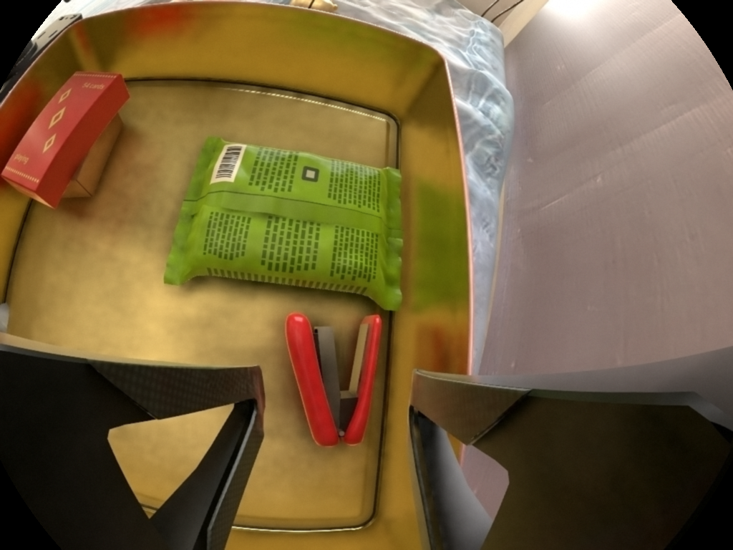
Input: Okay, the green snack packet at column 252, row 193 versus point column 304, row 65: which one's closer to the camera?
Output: the green snack packet at column 252, row 193
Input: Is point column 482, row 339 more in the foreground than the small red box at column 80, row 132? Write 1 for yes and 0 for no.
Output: 0
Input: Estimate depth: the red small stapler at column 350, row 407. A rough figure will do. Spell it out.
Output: twelve centimetres
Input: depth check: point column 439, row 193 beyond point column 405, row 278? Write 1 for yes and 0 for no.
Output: 0
